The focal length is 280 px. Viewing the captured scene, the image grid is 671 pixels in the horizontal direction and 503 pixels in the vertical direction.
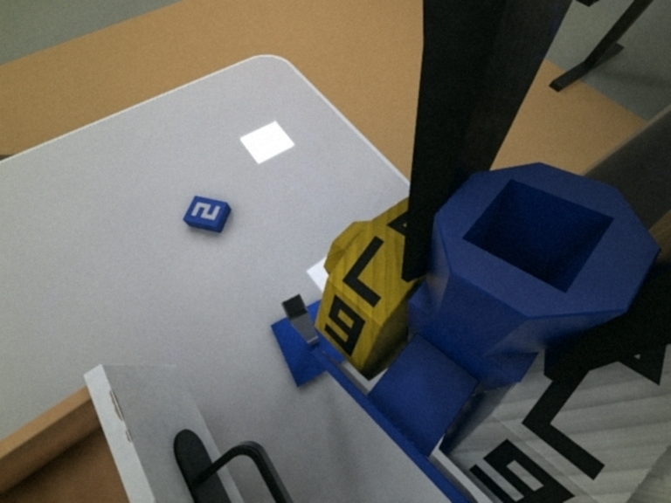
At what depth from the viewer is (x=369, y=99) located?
1.559m

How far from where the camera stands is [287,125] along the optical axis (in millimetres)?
467

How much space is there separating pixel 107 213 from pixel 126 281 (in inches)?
4.55

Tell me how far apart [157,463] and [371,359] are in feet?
0.456

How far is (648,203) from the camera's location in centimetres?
36.9

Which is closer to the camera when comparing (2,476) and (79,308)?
(2,476)

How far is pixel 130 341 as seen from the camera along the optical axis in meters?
0.328

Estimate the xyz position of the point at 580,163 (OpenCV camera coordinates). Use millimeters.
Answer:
(1250, -448, 1406)

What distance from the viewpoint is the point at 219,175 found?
42.4 cm

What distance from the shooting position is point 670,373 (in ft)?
0.155

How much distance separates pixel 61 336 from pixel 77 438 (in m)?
0.216

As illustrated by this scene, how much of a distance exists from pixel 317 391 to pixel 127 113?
54.2cm

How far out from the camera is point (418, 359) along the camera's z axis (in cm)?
7.1

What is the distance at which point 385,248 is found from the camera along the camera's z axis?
0.232 feet

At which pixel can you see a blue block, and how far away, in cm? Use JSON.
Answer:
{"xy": [205, 210], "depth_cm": 37.7}

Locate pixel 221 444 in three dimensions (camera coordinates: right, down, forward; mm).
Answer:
(-120, 203, 290)

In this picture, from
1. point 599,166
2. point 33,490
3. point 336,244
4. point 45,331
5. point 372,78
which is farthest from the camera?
point 372,78

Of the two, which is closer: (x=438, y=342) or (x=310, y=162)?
(x=438, y=342)
